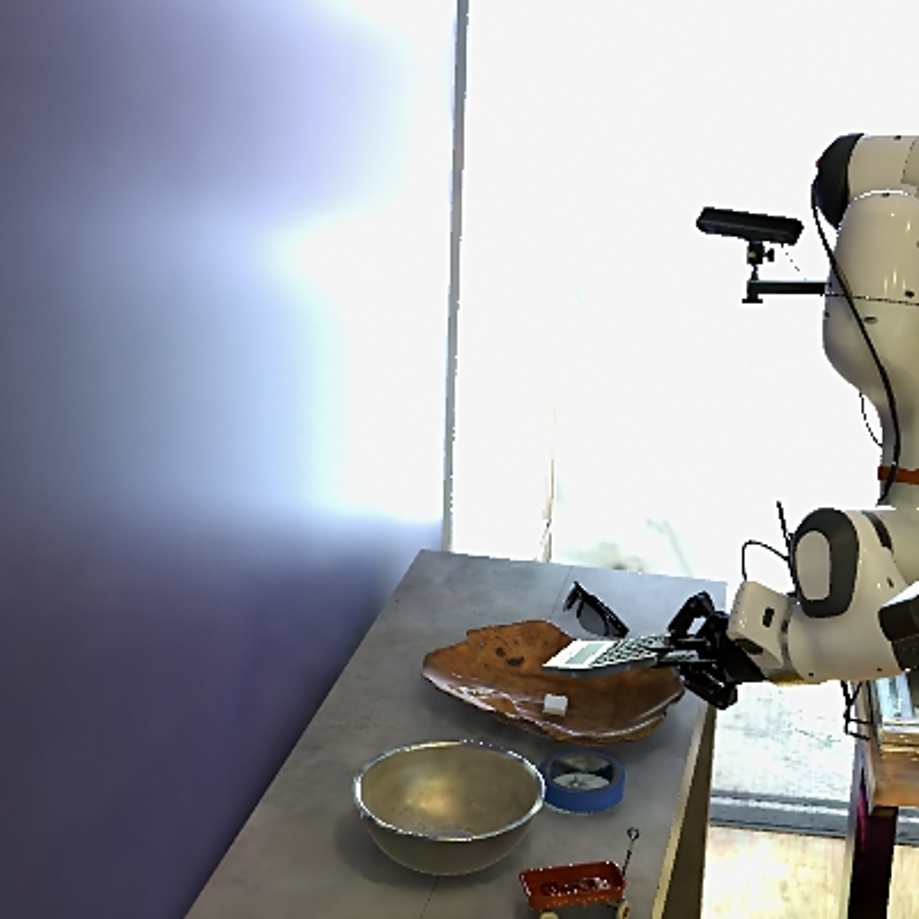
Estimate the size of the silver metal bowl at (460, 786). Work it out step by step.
True size ≈ 18.4 cm
Edge pixels: (356, 807), (539, 807)
Apparent size = 539 - 356 = 183 px
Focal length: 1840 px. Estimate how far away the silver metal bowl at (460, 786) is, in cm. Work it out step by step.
Distance from the camera = focal length × true size / apparent size = 1840 × 18.4 / 183 = 185.0 cm
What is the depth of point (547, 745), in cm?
213.4
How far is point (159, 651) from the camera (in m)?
1.652
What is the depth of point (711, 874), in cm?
324.8
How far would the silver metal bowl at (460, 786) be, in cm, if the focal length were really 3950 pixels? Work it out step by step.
Distance from the camera = focal length × true size / apparent size = 3950 × 18.4 / 183 = 397.2 cm
